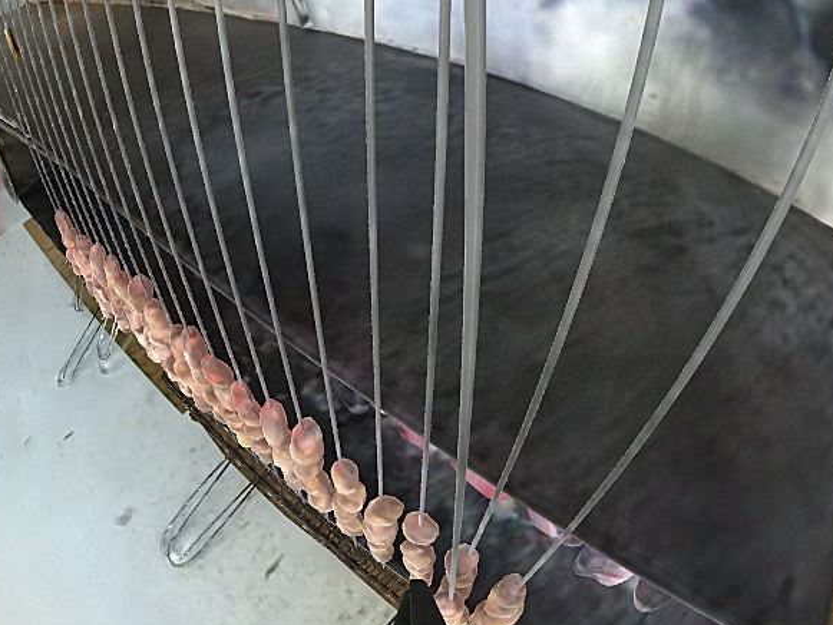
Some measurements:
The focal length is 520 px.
Guess how far the meat skewer at (498, 605) is from the lens. In cm, please. No need to be exact.
Answer: 19
I need the approach-axis distance from the fingertips to the spot at pixel (379, 45). In cm, please. No need to be exact.
Answer: 36
Given the gripper's current pointing direction, how far ahead of the fingertips is the spot at pixel (248, 248)? In cm, please. No need to be exact.
Answer: 14
What's the planar correction from the current tool axis to the meat skewer at (498, 605)? In cm, please. No need to be exact.
Answer: 4 right, 9 down
